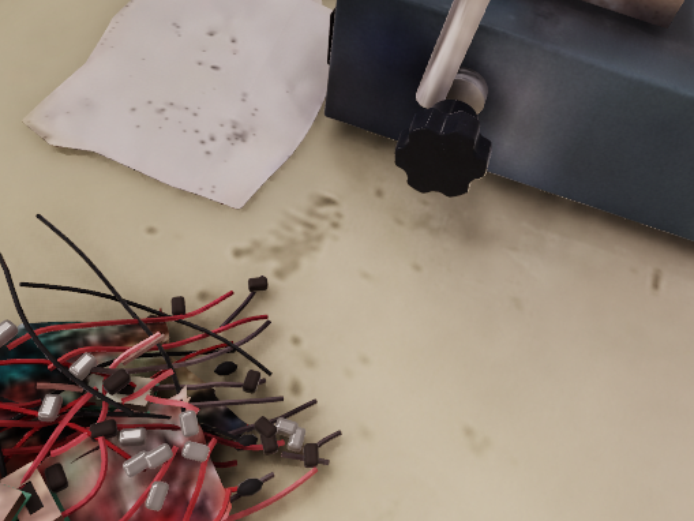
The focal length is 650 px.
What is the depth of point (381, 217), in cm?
23.7
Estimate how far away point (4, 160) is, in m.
0.223
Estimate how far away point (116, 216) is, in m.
0.217
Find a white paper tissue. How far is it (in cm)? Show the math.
Position in the image: (228, 77)
Edges: (99, 42), (316, 117)
Apparent size = sqrt((316 - 99)**2 + (117 - 42)**2) = 230 px
Physical size ~ 9.4 cm
Distance from the camera = focal length * physical size / apparent size = 650 * 9.4 / 230 = 26.6 cm
